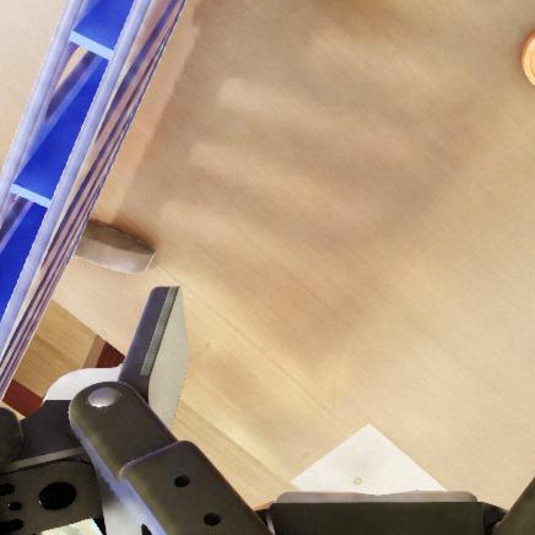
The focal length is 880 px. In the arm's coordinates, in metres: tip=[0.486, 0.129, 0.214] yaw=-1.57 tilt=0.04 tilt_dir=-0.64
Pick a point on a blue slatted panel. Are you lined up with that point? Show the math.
Blue slatted panel: at (23, 250)
Spot straight below the gripper: (344, 53)
Offset right in the picture: about -0.085 m
Offset up in the picture: about 0.002 m
Picture right, in the arm's axes = (cos(yaw), sin(yaw)) = (cos(-1.57), sin(-1.57)) = (0.001, -1.000)
Picture up, in the arm's axes = (-sin(yaw), cos(yaw)) = (1.000, 0.001)
Move = offset right * picture right + offset up * picture up = -0.085 * (0.001, -1.000) + 0.002 * (1.000, 0.001) = (0.002, 0.085) m
New position = tip + move = (0.486, 0.129) + (0.002, 0.085) = (0.488, 0.214) m
Length of the move = sqrt(0.002^2 + 0.085^2) = 0.085 m
Lined up (within 0.02 m)? 0.085 >= 0.02, so no
